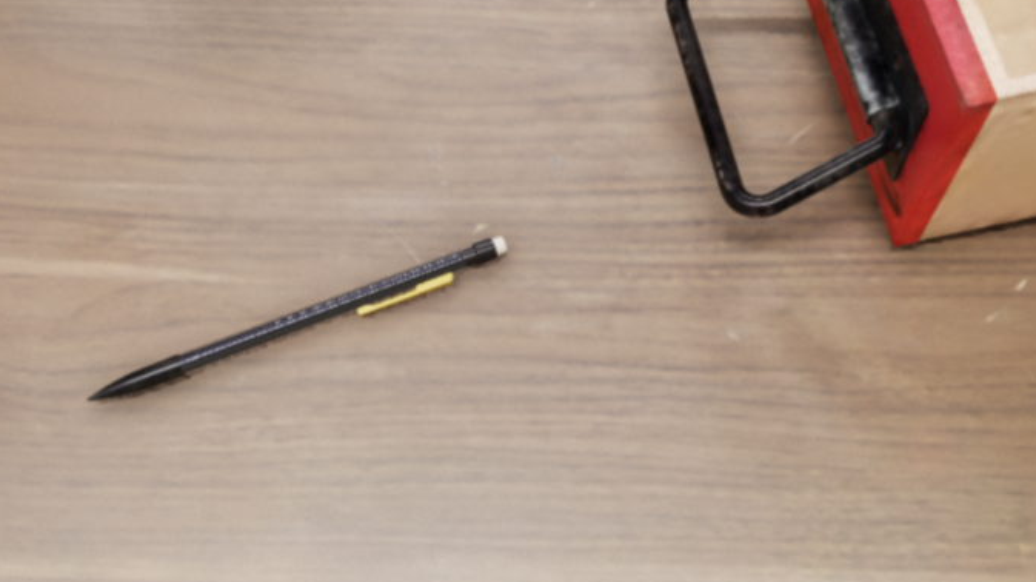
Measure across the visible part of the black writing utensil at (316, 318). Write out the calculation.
Real span ≈ 14.7 cm
Edge pixels: (98, 400), (506, 247)
Span in the image = sqrt((506 - 98)^2 + (400 - 247)^2) = 436 px
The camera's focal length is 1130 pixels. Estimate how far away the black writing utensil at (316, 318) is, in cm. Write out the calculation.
Depth = focal length * real span / span in the image = 1130 * 14.7 / 436 = 38.1 cm
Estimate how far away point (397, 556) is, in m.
0.366
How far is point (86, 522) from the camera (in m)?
0.368
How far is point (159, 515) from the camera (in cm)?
37.0
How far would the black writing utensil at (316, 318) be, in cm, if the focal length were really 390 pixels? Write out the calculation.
Depth = focal length * real span / span in the image = 390 * 14.7 / 436 = 13.1 cm
